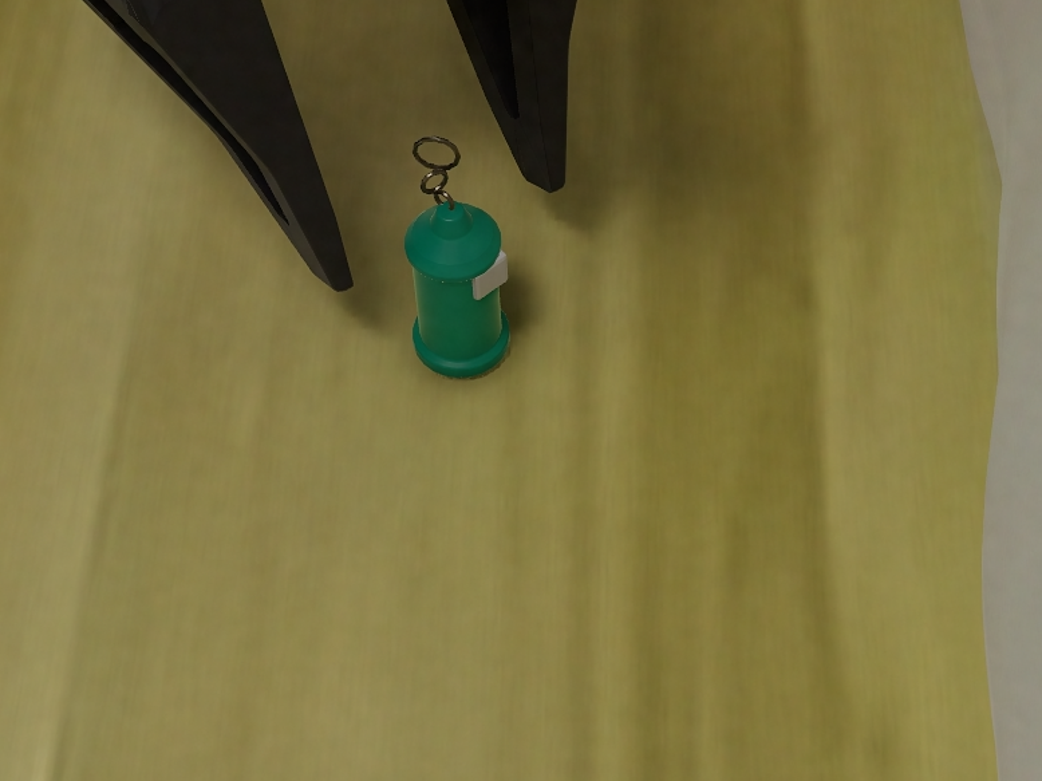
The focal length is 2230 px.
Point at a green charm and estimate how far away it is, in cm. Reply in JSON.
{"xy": [448, 255], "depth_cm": 40.7}
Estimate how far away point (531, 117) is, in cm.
42.1
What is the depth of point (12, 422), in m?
0.428
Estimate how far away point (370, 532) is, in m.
0.413
